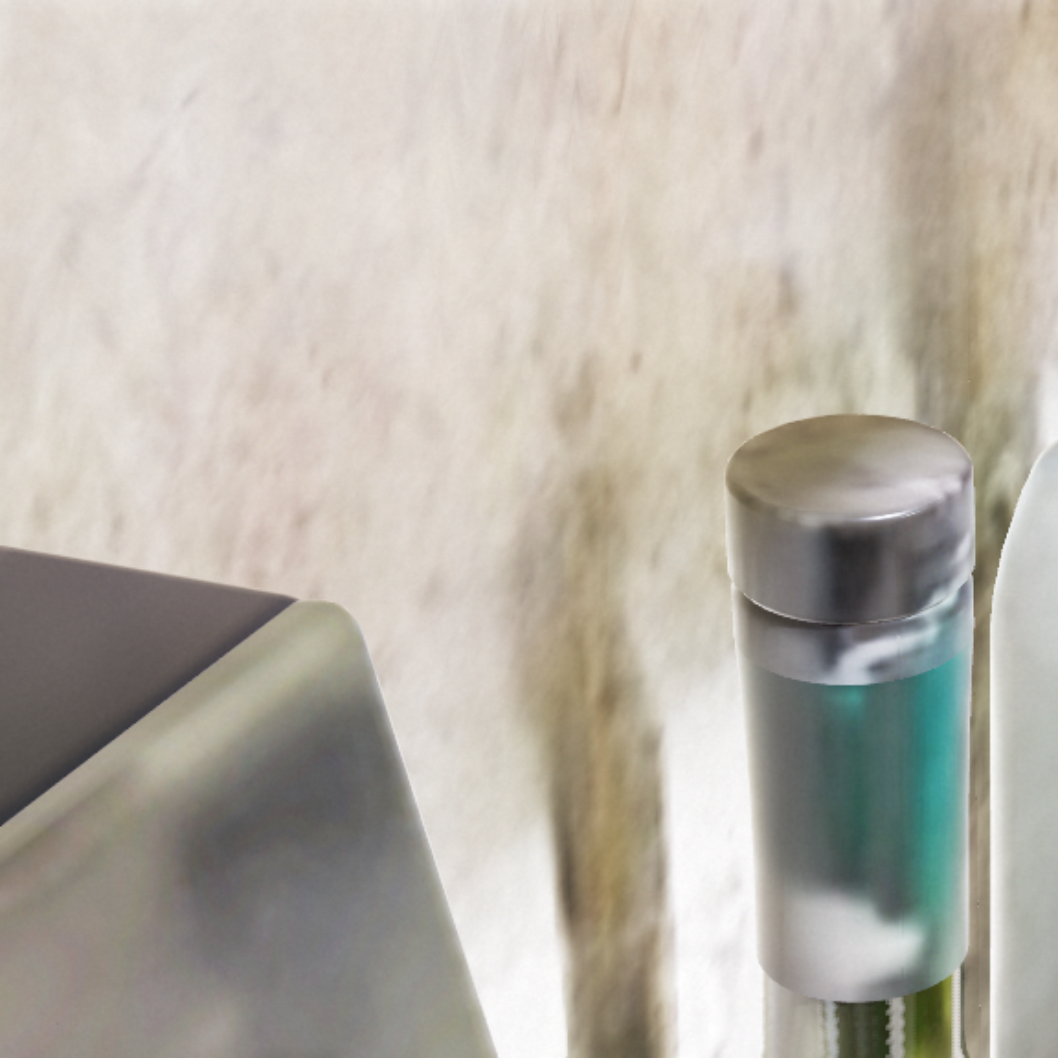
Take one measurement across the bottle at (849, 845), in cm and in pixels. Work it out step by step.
Actual size ≈ 2.7 cm
Edge pixels: (753, 845), (967, 845)
Size in the image = 967 - 753 = 214 px
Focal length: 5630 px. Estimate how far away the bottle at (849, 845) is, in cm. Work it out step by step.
Distance = focal length · actual size / size in the image = 5630 · 2.7 / 214 = 71.0 cm
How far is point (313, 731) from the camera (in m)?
0.47
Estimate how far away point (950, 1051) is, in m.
0.73
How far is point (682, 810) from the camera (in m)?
0.78
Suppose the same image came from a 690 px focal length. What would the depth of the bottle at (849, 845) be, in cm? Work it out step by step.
Distance = focal length · actual size / size in the image = 690 · 2.7 / 214 = 8.7 cm
